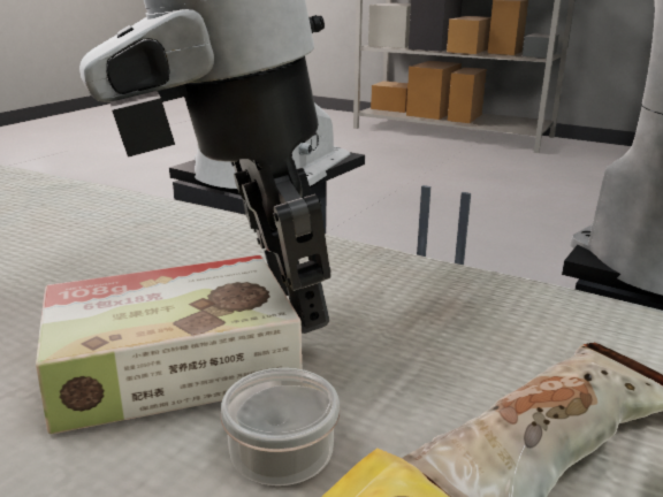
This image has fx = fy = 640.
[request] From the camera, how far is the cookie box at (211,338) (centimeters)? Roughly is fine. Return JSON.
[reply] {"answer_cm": 37}
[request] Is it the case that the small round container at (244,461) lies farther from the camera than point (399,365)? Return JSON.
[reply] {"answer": false}
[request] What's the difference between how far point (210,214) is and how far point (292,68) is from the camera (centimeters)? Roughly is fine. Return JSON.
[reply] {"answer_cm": 34}
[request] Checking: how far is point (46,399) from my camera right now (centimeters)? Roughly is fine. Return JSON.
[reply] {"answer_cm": 35}
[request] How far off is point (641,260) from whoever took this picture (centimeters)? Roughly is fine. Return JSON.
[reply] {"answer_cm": 53}
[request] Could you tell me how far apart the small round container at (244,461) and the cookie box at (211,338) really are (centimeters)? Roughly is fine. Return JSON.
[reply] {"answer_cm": 8}
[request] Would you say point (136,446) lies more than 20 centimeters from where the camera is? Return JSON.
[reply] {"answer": true}
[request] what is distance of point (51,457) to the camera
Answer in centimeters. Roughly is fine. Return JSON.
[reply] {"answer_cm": 35}
